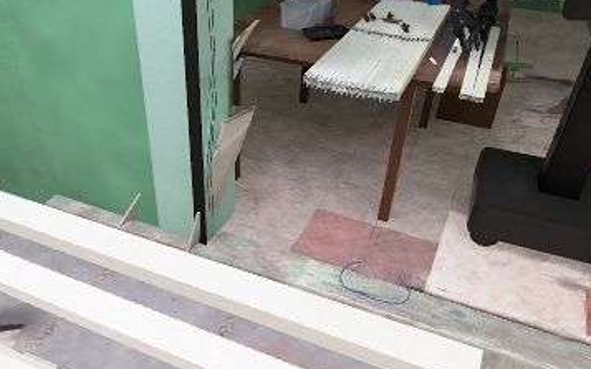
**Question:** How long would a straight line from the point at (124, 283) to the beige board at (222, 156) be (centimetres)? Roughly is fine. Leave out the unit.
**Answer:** 88

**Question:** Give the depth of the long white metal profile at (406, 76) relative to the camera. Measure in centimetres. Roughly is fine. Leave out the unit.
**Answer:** 201

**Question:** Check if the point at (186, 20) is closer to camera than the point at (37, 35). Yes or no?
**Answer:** yes

